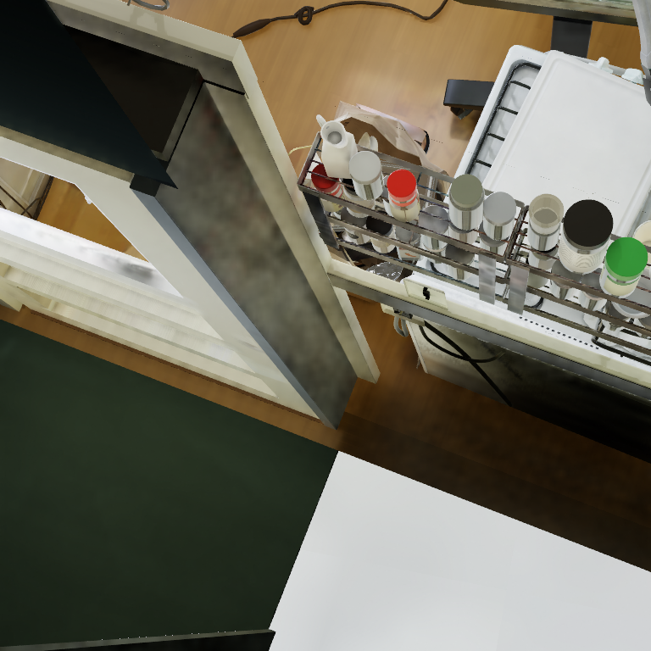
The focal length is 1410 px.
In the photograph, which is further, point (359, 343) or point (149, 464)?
point (149, 464)

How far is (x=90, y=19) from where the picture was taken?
1.577 m

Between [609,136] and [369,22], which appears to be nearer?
[609,136]

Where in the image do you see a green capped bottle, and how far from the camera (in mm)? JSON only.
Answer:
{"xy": [624, 265], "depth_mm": 1796}

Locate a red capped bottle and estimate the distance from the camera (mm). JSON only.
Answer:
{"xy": [404, 194], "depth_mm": 1866}

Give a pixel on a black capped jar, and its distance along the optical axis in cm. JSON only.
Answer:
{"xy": [589, 215], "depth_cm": 179.9}

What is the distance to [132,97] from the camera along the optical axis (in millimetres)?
1605

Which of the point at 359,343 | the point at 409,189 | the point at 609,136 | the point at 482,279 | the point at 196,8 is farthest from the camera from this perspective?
the point at 196,8

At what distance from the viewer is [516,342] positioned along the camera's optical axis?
239.4cm

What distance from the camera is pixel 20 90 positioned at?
4.720 feet

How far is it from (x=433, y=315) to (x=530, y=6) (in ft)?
2.764

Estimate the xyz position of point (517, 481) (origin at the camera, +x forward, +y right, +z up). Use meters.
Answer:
(3.521, 0.481, -0.390)

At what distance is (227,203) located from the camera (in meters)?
1.903

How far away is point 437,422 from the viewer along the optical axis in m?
3.574

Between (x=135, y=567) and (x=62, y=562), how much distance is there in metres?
0.195

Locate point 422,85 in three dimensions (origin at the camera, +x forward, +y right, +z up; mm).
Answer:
(3767, 260, 644)

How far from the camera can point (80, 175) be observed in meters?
1.702

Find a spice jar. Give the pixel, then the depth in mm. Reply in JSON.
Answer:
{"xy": [472, 193], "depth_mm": 1856}

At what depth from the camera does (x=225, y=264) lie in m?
1.998

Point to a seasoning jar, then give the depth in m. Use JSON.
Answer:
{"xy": [364, 183], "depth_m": 1.905}

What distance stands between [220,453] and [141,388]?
27.7 cm

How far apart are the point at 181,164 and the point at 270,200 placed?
425 millimetres
